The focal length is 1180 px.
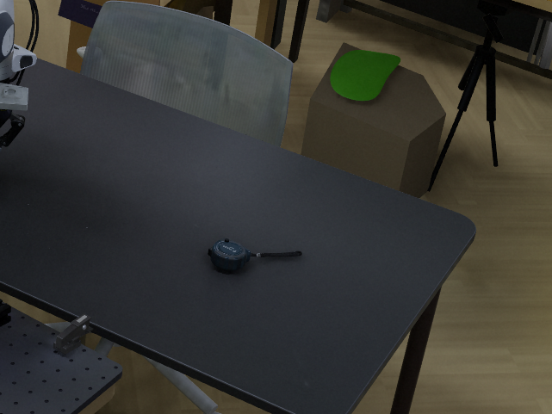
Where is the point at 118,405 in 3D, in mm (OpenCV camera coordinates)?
(-367, 464, 2743)

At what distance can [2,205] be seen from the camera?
2072 mm

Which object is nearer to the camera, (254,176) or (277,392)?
(277,392)

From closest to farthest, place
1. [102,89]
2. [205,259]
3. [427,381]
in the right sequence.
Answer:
[205,259]
[102,89]
[427,381]

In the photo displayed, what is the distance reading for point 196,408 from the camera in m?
2.771

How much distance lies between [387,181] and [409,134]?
16.3 centimetres

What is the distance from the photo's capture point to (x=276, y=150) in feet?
7.769

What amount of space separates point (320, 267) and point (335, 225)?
14.3 centimetres

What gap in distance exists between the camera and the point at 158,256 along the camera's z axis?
200.4 cm

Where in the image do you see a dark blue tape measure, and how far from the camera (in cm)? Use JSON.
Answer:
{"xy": [228, 260], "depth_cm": 196.9}

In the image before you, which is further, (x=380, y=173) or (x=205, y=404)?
(x=380, y=173)

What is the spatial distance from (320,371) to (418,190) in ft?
6.374

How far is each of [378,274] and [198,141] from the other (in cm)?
51.9

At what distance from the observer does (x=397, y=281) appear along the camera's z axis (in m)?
2.036

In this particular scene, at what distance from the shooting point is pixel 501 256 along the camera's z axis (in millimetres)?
3499

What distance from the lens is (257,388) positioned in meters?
1.754

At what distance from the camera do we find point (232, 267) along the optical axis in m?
1.977

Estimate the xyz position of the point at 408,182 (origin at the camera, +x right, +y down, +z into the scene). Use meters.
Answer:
(0.402, -0.076, 3.569)
